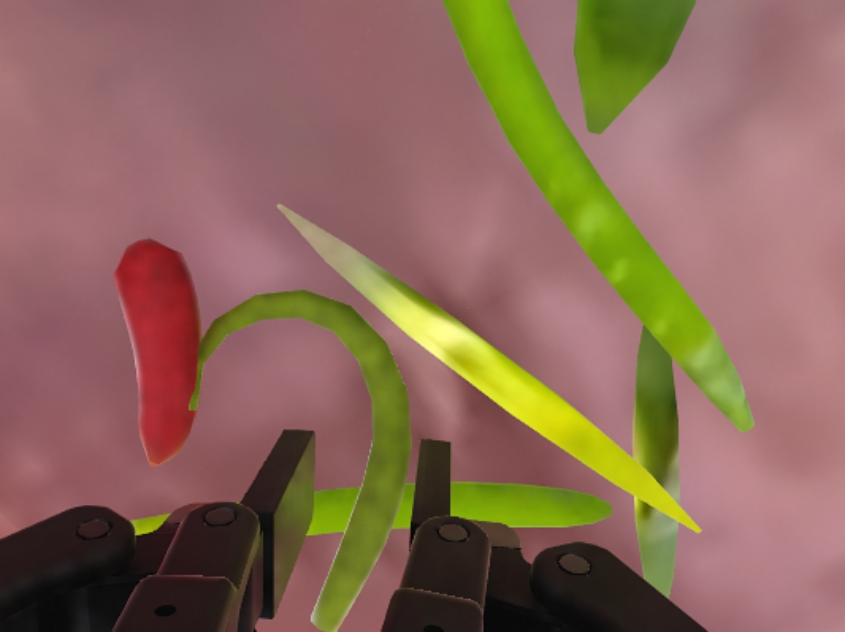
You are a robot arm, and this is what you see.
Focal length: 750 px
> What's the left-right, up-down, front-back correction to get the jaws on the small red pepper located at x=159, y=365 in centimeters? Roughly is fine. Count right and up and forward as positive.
[-5, +2, +2]
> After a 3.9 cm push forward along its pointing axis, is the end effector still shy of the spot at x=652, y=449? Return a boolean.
False
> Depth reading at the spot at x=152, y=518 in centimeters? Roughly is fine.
21
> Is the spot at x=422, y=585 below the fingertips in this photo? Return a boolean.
True
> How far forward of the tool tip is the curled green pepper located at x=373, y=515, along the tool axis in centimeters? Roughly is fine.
2
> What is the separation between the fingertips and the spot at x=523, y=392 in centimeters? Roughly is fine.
4
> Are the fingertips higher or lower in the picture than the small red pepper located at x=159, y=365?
Lower
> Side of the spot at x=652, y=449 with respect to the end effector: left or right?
right
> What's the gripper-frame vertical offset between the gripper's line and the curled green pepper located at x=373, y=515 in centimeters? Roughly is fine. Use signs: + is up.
-2
